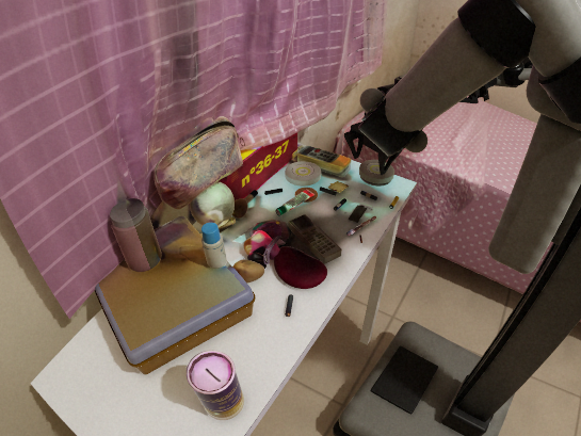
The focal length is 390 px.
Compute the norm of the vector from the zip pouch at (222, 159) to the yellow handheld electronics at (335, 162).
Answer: 342mm
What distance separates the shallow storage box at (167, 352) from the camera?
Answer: 587mm
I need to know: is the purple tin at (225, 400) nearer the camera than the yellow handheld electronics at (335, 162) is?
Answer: Yes
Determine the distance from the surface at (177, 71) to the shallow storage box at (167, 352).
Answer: 492mm
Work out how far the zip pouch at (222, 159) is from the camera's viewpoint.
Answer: 768mm
